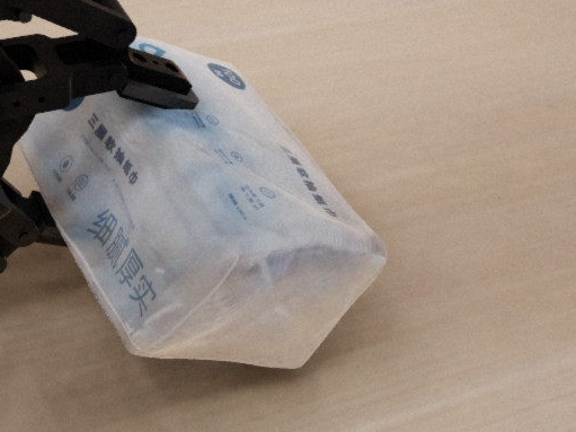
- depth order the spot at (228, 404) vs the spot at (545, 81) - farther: spot at (545, 81)
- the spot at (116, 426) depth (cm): 43.7
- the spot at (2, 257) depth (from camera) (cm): 44.4
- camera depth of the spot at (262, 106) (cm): 49.4
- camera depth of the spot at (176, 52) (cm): 47.8
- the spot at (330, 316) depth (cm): 43.9
